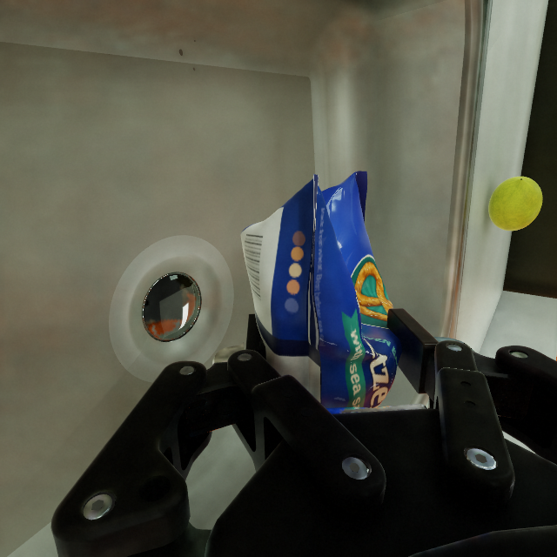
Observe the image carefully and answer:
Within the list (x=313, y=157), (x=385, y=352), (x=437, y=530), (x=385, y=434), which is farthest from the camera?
(x=313, y=157)

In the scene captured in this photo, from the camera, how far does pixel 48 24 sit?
14.0cm

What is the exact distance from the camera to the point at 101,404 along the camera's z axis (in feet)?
0.610

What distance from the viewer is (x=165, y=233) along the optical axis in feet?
0.662

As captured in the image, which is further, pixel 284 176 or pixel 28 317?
pixel 284 176

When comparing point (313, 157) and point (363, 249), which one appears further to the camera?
point (313, 157)

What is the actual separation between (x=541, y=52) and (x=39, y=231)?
840mm

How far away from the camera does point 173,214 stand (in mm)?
204

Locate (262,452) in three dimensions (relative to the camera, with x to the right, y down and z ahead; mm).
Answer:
(-5, 49, 99)

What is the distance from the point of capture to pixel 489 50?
11.35 inches

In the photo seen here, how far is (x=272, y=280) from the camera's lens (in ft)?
0.389

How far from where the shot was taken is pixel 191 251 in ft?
0.720

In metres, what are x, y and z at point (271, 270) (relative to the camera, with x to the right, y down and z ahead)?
(-0.002, -0.003, 0.119)

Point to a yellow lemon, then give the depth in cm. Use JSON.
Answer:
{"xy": [512, 207], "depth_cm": 38.0}

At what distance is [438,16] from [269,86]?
0.129m

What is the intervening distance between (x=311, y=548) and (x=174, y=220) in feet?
0.582

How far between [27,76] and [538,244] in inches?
34.32

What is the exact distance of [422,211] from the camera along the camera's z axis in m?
0.309
